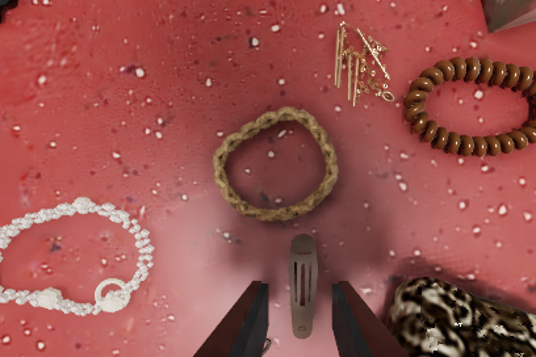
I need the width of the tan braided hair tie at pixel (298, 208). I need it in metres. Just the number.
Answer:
0.057
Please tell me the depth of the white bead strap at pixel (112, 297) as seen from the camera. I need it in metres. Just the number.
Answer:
0.127
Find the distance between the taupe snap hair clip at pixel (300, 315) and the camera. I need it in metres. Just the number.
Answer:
0.130
